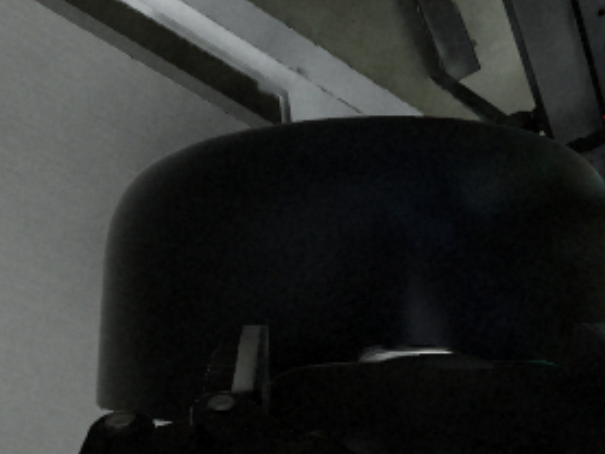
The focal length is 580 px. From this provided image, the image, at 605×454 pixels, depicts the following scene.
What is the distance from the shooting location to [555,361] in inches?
7.24

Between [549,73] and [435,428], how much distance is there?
1.336ft

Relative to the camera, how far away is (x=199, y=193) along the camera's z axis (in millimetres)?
199

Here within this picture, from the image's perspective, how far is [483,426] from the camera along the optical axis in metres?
0.131

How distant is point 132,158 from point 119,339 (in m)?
0.246

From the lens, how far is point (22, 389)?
53.5 cm

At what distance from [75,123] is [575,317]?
14.05 inches

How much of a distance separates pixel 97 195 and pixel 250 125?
0.132 meters

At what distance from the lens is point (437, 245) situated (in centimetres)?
18.0

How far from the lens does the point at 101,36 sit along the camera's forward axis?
40.2cm

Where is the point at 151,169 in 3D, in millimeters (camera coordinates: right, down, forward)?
(-60, -22, 228)

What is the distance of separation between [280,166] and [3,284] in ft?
1.269

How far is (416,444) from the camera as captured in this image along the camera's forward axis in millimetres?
129

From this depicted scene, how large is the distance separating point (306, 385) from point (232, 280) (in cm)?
5.4

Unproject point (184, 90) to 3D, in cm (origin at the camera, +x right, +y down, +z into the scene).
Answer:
(-8.5, -9.6, 41.5)

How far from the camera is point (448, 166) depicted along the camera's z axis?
188 mm

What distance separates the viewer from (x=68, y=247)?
0.467m

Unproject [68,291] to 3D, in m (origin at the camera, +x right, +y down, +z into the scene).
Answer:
(-0.202, 0.056, 0.487)
